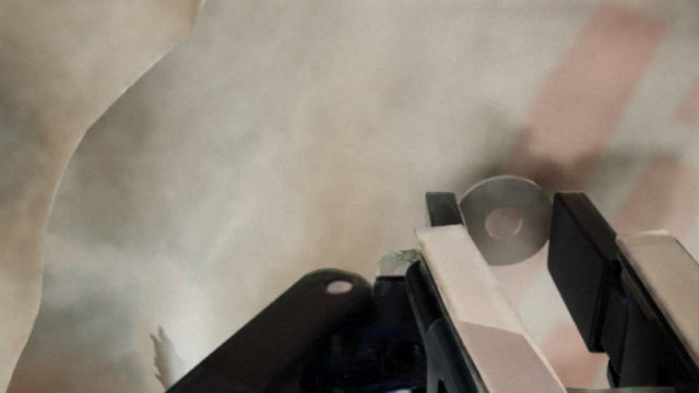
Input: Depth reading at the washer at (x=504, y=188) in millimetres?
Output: The camera is 163 millimetres from the washer at (x=504, y=188).
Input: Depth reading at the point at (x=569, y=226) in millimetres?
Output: The camera is 151 millimetres from the point at (x=569, y=226).
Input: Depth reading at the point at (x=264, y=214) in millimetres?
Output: The camera is 170 millimetres from the point at (x=264, y=214).
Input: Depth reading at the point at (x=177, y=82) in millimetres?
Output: The camera is 163 millimetres from the point at (x=177, y=82).
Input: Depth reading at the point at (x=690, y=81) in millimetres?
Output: The camera is 166 millimetres from the point at (x=690, y=81).
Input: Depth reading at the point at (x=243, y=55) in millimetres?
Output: The camera is 159 millimetres from the point at (x=243, y=55).
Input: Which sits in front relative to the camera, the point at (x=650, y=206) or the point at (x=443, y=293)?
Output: The point at (x=443, y=293) is closer.
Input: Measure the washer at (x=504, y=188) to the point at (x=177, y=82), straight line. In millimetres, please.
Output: Close to 83 millimetres.
